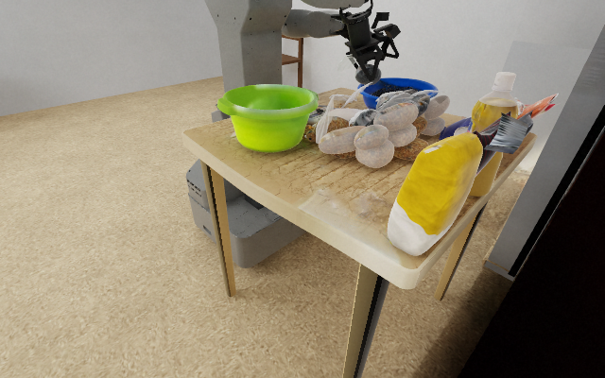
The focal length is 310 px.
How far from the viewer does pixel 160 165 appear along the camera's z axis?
7.524 feet

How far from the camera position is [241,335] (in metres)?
1.219

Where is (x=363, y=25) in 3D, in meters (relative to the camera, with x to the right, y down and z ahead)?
(0.156, -0.419, 0.801)

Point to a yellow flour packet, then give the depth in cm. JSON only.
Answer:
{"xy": [445, 183], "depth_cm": 45.2}

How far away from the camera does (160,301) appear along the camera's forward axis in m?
1.337

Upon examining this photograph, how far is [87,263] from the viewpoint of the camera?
4.940ft

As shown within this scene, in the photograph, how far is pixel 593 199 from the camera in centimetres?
53.6

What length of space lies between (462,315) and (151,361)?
1237 mm

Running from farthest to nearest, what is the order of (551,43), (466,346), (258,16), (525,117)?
1. (551,43)
2. (466,346)
3. (258,16)
4. (525,117)

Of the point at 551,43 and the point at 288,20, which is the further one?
the point at 551,43

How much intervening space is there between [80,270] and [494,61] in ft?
9.191

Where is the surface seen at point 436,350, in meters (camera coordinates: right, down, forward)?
(0.508, 0.613, 1.191)

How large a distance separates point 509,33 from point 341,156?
79.47 inches

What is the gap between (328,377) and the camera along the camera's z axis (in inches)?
43.27

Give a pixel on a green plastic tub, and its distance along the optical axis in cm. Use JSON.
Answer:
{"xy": [274, 123], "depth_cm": 79.2}

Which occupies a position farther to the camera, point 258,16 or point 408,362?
point 408,362

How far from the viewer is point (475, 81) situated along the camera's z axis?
7.638 ft

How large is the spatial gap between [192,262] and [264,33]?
1.077 metres

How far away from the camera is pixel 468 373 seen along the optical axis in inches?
34.99
